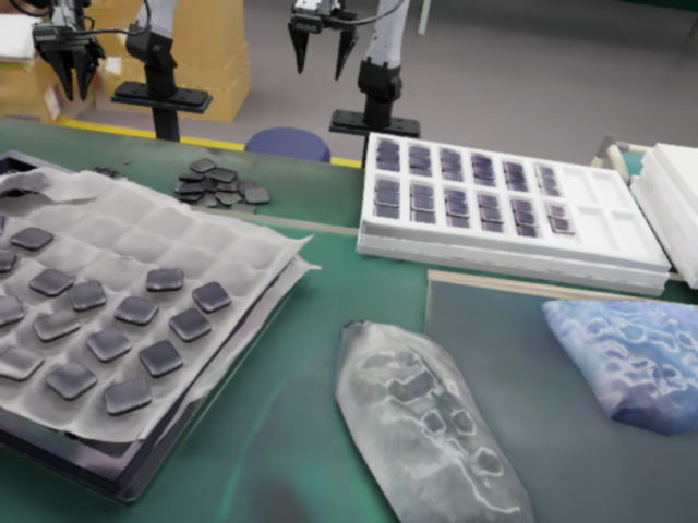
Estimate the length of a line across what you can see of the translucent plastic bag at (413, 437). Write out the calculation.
True size ≈ 15.0 cm
Edges: (366, 464), (474, 404)
Size in the image = √((474 − 366)² + (464 − 404)²) = 124 px
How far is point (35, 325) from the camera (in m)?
0.619
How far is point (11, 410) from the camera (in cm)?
54.5
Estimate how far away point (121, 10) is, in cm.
245.3
